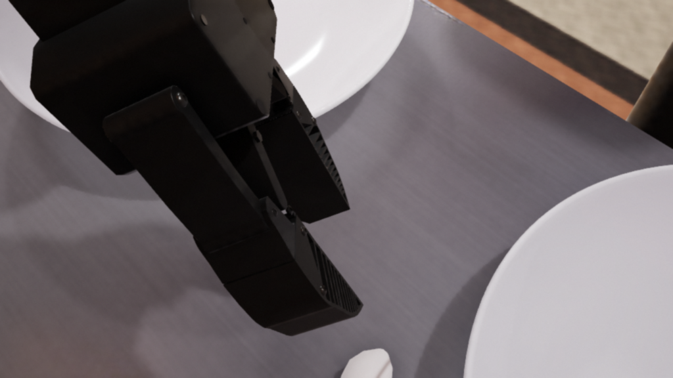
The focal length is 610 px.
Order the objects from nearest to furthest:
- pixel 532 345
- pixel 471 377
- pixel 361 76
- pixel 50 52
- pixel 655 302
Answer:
pixel 50 52
pixel 471 377
pixel 532 345
pixel 655 302
pixel 361 76

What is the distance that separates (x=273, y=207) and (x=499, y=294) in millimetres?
167

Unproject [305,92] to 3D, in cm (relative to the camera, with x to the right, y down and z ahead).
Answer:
(-2.2, -6.9, 43.2)

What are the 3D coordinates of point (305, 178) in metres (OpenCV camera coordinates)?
(-0.015, -0.005, 0.285)

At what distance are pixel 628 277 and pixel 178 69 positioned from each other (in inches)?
11.62

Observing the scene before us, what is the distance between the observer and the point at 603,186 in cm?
34.8

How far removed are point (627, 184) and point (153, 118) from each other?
0.288 metres

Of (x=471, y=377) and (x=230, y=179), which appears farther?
(x=471, y=377)

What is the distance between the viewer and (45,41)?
174 millimetres

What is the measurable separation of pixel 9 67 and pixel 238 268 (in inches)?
12.03

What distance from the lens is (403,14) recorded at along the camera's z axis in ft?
1.425

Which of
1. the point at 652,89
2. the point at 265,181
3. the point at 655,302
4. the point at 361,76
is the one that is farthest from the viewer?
the point at 652,89

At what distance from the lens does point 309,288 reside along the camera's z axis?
20.4 centimetres

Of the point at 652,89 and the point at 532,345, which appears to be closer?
the point at 532,345

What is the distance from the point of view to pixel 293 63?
0.461 metres

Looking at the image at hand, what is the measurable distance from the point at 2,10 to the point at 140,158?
0.354 m

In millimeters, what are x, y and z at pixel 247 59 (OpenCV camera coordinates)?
(-27, -39, 183)

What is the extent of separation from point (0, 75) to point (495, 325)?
347 mm

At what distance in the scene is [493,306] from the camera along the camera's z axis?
0.311 meters

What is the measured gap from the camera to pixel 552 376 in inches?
12.63

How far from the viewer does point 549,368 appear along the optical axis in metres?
0.322

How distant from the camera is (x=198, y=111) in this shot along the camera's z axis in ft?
0.578

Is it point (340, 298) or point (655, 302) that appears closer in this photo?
point (340, 298)
